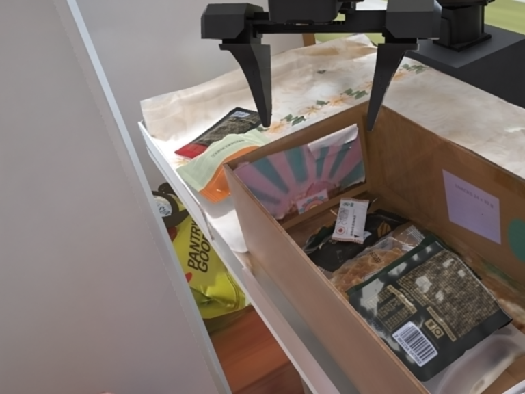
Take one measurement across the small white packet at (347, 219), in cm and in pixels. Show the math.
True size ≈ 2.5 cm
Edges: (337, 218), (365, 222)
Size in the image = sqrt((365 - 337)^2 + (222 - 218)^2) = 28 px
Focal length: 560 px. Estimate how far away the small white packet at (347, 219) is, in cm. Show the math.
Distance from the camera = focal length * true size / size in the image = 560 * 2.5 / 28 = 50.0 cm
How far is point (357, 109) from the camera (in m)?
0.56
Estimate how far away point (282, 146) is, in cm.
53.9
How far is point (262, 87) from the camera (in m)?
0.47
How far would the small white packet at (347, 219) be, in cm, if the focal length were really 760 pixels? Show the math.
Distance from the camera = focal length * true size / size in the image = 760 * 2.5 / 28 = 67.9 cm
